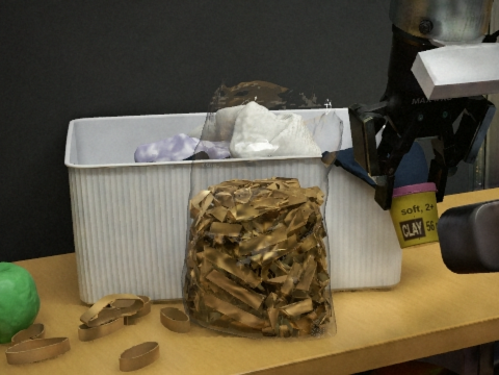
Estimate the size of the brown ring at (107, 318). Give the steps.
True size: about 6.8 cm
Opposite edges: (80, 318), (140, 298)
Apparent size = sqrt((140 - 80)^2 + (318 - 298)^2) = 63 px
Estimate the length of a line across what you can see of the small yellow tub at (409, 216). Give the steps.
True size: about 5.1 cm
Opposite edges: (411, 193), (418, 247)
Apparent size = sqrt((418 - 411)^2 + (247 - 193)^2) = 54 px
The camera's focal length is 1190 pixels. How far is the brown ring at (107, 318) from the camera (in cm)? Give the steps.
Depth = focal length * true size / apparent size = 1190 * 6.8 / 63 = 128.4 cm
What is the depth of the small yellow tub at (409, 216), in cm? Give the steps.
Depth = focal length * true size / apparent size = 1190 * 5.1 / 54 = 112.4 cm
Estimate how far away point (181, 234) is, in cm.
129.6
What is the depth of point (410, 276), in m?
1.411
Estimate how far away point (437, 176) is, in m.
1.126
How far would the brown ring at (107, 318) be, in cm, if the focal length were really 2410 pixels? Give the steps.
Depth = focal length * true size / apparent size = 2410 * 6.8 / 63 = 260.1 cm
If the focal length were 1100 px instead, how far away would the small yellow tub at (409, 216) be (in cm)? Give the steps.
Depth = focal length * true size / apparent size = 1100 * 5.1 / 54 = 103.9 cm
